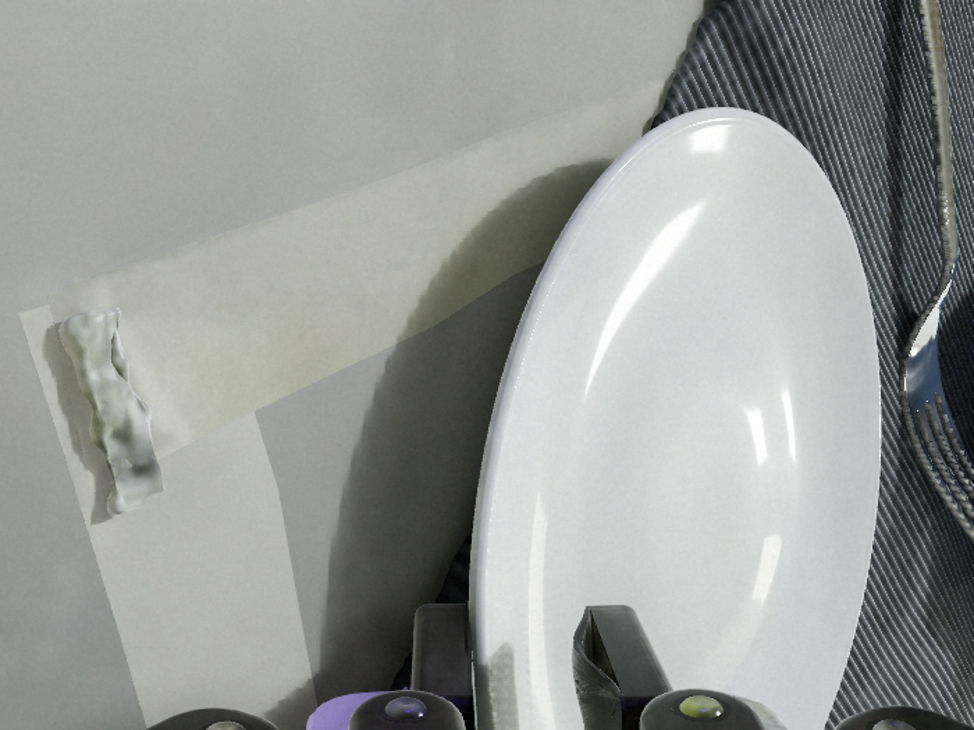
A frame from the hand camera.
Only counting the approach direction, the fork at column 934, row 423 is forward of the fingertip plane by 151 mm.
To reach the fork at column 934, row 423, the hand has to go right.
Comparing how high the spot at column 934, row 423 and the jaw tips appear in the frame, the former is higher.
